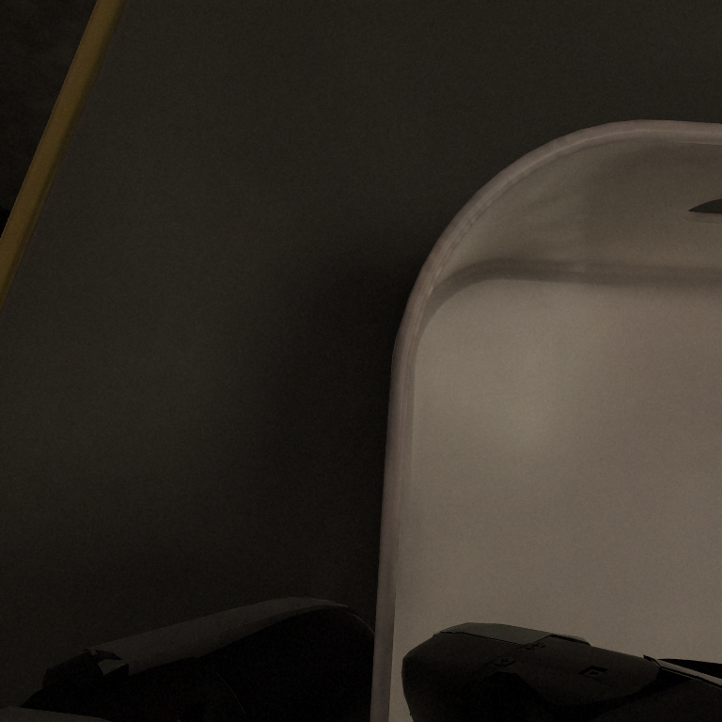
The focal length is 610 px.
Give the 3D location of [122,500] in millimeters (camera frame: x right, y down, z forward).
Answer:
(-70, 41, 180)

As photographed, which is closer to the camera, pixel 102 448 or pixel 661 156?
pixel 661 156

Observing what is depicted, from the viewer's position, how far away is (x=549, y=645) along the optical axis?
0.302ft

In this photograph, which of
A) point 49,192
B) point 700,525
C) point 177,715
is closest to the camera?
point 177,715

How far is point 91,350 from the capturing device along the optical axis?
0.178 m

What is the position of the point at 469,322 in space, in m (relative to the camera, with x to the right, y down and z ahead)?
(0.033, -0.012, 0.187)

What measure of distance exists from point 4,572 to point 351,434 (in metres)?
0.108

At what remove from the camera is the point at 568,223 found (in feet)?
0.474

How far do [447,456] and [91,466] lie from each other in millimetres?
106

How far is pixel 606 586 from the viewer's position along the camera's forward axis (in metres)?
0.194

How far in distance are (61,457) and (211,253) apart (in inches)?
2.90

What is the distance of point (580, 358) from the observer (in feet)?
0.626

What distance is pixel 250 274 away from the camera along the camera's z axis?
0.598 feet

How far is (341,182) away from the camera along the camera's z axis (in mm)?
184

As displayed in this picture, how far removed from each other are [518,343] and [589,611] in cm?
8.8

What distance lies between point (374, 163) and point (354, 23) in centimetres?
4.2

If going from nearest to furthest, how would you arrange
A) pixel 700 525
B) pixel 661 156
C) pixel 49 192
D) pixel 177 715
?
1. pixel 177 715
2. pixel 661 156
3. pixel 49 192
4. pixel 700 525

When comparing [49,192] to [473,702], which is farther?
[49,192]

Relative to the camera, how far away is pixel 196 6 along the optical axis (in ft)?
0.586

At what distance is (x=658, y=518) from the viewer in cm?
19.5

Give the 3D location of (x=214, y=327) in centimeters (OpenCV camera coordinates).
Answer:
(-4.3, -1.0, 18.1)

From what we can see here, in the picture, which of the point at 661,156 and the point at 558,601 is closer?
the point at 661,156

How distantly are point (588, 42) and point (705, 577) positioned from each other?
17.4 cm
